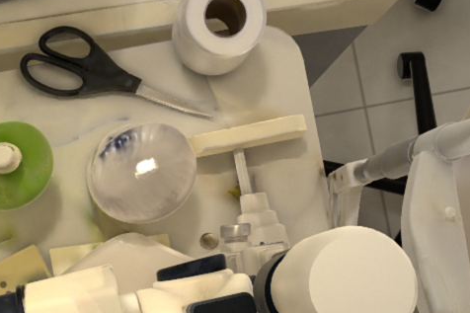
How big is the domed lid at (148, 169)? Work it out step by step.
Real size ≈ 10.4 cm
Endpoints: (105, 213), (183, 135)
Apparent size = sqrt((183 - 105)^2 + (213 - 135)^2) = 110 px
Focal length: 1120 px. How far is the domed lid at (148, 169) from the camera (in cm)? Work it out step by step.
Distance = focal length * real size / apparent size = 1120 * 10.4 / 110 = 105.9 cm
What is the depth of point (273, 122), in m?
1.10
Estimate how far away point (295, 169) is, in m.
1.15
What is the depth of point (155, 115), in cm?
114.8
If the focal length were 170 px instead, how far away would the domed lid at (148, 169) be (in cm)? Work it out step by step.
Distance = focal length * real size / apparent size = 170 * 10.4 / 110 = 16.1 cm
